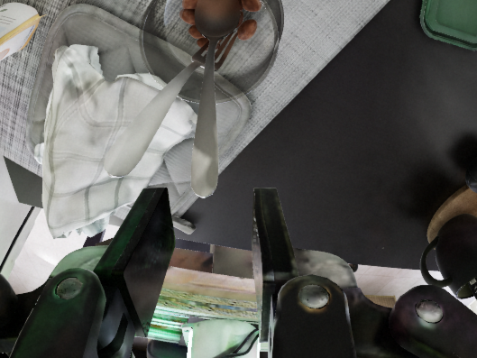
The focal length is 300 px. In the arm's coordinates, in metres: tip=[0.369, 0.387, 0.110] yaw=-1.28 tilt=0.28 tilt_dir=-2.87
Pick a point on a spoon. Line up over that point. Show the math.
Spoon: at (220, 17)
Spot straight below the gripper: (230, 48)
Offset right in the image ≈ -0.008 m
Offset up in the image ≈ 0.026 m
Image right, in the arm's axes = (cos(yaw), sin(yaw)) = (cos(-1.28), sin(-1.28)) = (0.287, -0.958)
Image up, in the arm's axes = (-sin(yaw), cos(yaw)) = (0.958, 0.287)
Move = offset right × image right + offset up × image up = -0.008 × (0.287, -0.958) + 0.026 × (0.958, 0.287) = (0.023, 0.015) m
New position = tip + move = (0.369, 0.387) + (0.023, 0.015) = (0.392, 0.402) m
Distance to move = √(0.023² + 0.015²) = 0.027 m
Lined up already (within 0.02 m)? 0.027 ≥ 0.02, so no
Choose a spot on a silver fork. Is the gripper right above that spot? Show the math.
Silver fork: at (144, 133)
Spot straight below the gripper: (230, 48)
Offset right in the image ≈ -0.036 m
Offset up in the image ≈ -0.004 m
Image right, in the arm's axes = (cos(yaw), sin(yaw)) = (cos(-1.28), sin(-1.28)) = (0.287, -0.958)
Image up, in the arm's axes = (-sin(yaw), cos(yaw)) = (0.958, 0.287)
Move = offset right × image right + offset up × image up = -0.036 × (0.287, -0.958) + (-0.004) × (0.958, 0.287) = (-0.014, 0.033) m
New position = tip + move = (0.369, 0.387) + (-0.014, 0.033) = (0.355, 0.420) m
Distance to move = √((-0.014)² + 0.033²) = 0.036 m
Lined up (within 0.02 m)? 0.036 ≥ 0.02, so no
